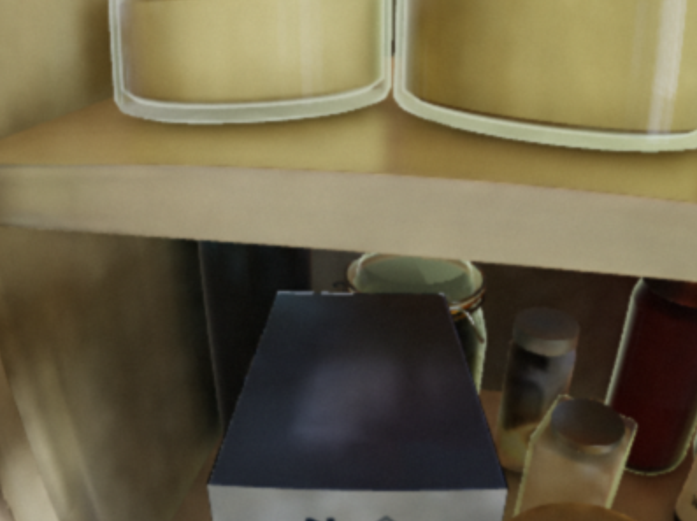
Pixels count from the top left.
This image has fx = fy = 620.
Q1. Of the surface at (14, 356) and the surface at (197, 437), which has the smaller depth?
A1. The surface at (14, 356).

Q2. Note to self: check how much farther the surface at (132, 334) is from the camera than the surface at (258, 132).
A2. About 115 mm.

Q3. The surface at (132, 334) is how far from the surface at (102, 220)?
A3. About 149 mm.

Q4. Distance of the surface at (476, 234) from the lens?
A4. About 137 mm.

